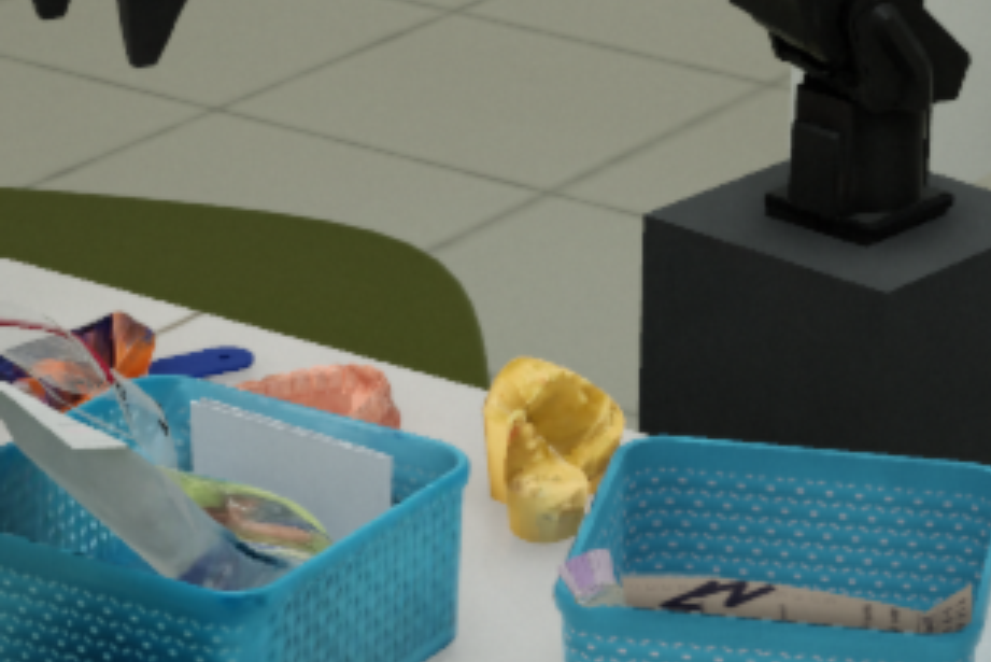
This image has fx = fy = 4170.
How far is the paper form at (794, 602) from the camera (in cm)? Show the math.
True size: about 11.4 cm
Edge pixels: (623, 596), (971, 610)
Apparent size = sqrt((971 - 623)^2 + (610 - 596)^2) = 348 px
Depth = focal length * true size / apparent size = 4170 * 11.4 / 348 = 136.6 cm
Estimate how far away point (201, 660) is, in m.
1.363
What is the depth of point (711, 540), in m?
1.505
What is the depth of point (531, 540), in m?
1.564
